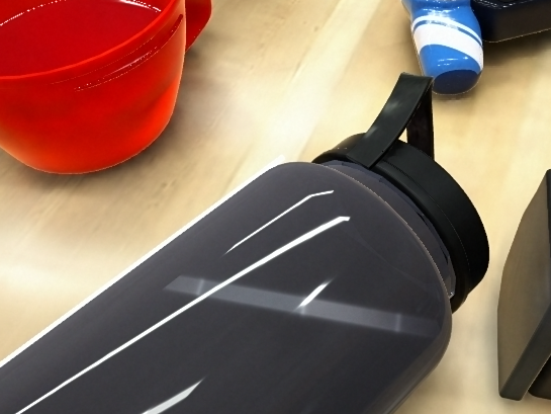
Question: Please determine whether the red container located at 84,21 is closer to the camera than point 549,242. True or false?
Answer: False

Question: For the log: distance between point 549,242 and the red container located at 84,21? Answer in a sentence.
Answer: The straight-line distance between point 549,242 and the red container located at 84,21 is 274 mm.

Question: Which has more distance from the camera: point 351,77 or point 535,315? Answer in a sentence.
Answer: Of point 535,315 and point 351,77, the more distant from the viewpoint is point 351,77.

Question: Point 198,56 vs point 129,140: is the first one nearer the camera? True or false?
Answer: False

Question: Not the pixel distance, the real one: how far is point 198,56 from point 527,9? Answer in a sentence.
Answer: Measured point to point, point 198,56 and point 527,9 are 192 mm apart.

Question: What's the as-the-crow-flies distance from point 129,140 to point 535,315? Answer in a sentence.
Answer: The estimated distance from point 535,315 to point 129,140 is 203 mm.

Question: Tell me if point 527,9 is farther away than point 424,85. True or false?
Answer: True

